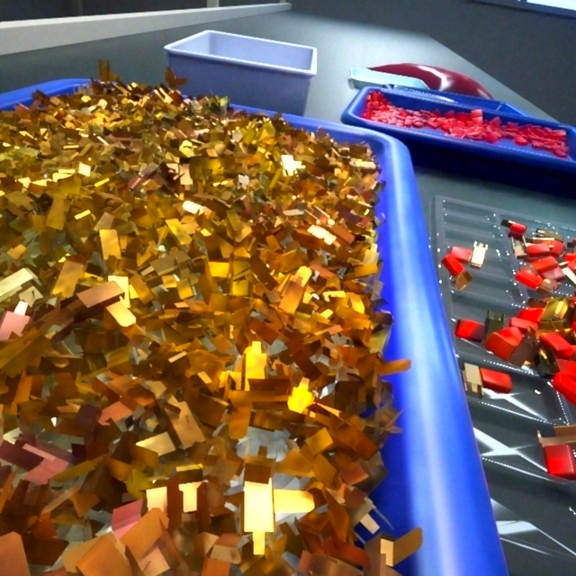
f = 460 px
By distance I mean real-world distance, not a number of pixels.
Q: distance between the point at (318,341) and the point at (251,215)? approx 85 millimeters
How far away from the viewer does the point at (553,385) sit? It's 172 millimeters away.
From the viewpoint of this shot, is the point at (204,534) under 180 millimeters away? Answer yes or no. Yes
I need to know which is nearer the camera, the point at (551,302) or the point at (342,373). The point at (342,373) is closest.
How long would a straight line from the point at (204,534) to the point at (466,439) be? Roughly 63 millimeters.
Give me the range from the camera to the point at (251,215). Depth: 194 millimeters.
